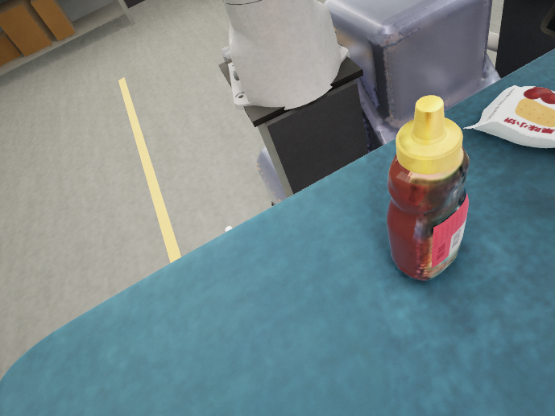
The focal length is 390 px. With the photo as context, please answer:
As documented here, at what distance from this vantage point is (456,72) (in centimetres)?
64.6

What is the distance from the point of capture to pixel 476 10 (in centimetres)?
58.5

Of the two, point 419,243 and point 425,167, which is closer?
point 425,167

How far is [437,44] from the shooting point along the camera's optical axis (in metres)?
0.596

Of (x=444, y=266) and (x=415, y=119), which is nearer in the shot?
(x=415, y=119)

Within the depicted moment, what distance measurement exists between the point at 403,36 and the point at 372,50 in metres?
0.047

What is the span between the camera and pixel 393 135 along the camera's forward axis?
2.215 ft

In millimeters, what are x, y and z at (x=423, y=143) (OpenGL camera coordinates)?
(87, 38, -232)

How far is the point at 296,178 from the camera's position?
24.55 inches

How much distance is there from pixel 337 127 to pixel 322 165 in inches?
2.66

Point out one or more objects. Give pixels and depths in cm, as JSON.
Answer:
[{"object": "honey bottle", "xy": [438, 197], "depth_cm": 24.7}, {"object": "white snack packet", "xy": [518, 121], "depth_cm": 38.2}]

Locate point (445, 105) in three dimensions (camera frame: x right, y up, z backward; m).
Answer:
(0.293, 0.180, -0.679)

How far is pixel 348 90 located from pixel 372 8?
0.159 metres

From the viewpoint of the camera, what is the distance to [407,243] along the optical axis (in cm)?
28.6

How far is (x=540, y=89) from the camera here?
1.299 feet

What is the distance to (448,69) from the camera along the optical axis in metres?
0.636

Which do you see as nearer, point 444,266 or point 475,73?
point 444,266

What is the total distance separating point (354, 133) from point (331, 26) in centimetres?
15.7
